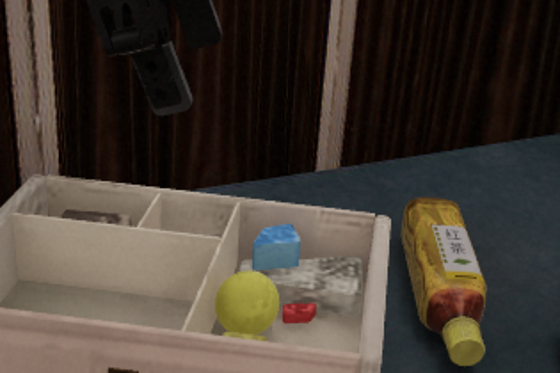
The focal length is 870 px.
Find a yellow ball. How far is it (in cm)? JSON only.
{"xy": [244, 308], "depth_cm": 43.0}
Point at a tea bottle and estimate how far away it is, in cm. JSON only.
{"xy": [434, 228], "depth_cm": 84.3}
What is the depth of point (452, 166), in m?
1.092
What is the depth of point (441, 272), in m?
0.778
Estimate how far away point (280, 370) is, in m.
0.380
